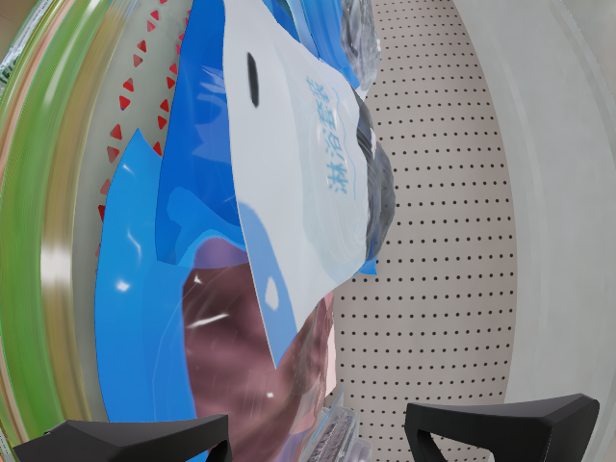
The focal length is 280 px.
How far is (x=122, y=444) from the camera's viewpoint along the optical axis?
0.033 m

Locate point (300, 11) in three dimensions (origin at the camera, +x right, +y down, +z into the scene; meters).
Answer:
(-0.003, -0.106, 0.105)

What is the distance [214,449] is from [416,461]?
0.253 ft

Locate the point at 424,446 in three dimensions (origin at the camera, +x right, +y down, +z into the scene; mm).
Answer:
(43, 80, 75)

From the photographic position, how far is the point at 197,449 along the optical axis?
2.28 inches

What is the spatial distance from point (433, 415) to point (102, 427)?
0.311 feet

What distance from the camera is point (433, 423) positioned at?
7.1cm

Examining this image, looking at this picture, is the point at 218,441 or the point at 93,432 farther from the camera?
the point at 218,441

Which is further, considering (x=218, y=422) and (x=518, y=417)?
(x=218, y=422)

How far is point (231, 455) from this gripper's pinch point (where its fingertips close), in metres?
0.039

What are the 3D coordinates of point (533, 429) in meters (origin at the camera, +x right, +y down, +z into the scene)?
(0.045, 0.039, 0.032)

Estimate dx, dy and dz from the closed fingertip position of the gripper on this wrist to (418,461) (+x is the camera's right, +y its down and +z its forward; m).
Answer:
(0.036, 0.007, -0.022)

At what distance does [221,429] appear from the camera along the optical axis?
7.7 cm

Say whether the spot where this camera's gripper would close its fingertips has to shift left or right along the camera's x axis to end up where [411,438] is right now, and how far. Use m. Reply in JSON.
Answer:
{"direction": "right", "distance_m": 0.036}

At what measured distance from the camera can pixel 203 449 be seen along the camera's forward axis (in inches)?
2.40

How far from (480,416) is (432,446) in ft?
0.138

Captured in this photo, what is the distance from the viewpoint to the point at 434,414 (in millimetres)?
72

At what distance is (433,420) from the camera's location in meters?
0.071

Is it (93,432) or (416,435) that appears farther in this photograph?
(416,435)

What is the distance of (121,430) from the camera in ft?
0.131

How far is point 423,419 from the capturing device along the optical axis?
3.08 inches

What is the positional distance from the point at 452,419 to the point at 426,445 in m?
0.029
